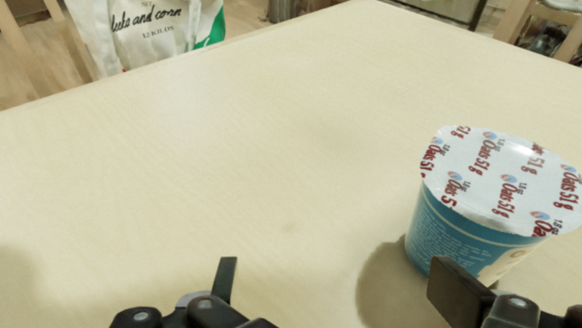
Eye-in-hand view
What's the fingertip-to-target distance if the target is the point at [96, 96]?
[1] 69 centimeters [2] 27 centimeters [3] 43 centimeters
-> [3] 43 centimeters
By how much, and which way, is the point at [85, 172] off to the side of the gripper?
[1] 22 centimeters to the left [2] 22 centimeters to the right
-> [1] 22 centimeters to the left
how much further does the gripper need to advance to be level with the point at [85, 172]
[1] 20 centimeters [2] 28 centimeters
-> [1] 20 centimeters
